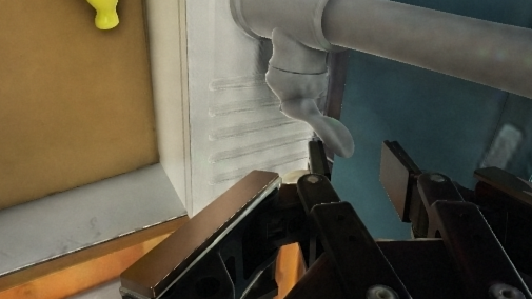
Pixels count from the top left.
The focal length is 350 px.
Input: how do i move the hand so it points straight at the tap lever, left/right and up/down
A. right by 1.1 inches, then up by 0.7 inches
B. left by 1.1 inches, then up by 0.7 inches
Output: B.
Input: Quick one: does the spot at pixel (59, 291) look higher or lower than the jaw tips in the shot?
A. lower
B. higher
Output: A.
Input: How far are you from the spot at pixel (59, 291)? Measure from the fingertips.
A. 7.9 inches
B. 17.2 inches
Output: A.
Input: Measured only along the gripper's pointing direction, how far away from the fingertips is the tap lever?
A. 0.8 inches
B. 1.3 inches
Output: B.
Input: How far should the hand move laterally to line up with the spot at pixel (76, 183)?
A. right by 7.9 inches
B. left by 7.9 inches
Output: B.
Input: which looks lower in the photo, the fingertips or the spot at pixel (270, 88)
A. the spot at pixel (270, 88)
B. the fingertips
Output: B.
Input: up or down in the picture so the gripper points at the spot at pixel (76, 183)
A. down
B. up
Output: A.
